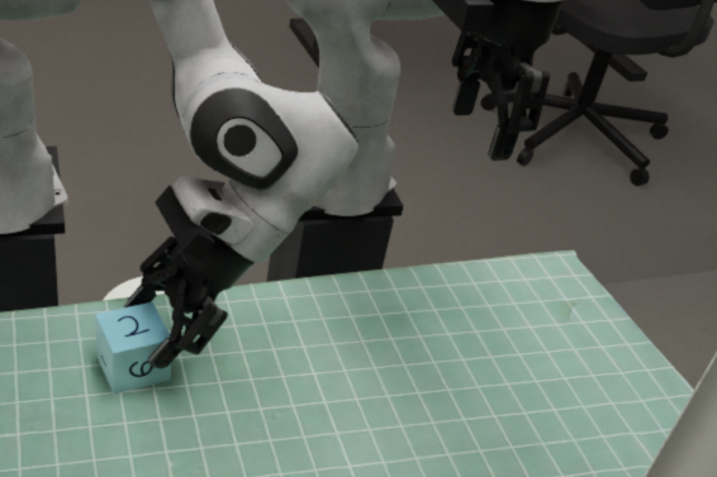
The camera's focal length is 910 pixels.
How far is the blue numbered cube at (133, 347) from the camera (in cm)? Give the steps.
Real span: about 9.4 cm
Edges: (125, 307), (141, 386)
Apparent span = sqrt((141 - 125)^2 + (386 - 307)^2) = 81 px
Distance = focal length * real span / apparent span = 910 * 9.4 / 81 = 105.6 cm
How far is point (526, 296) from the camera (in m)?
1.244
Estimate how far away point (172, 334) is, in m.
0.991
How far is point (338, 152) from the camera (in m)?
0.928
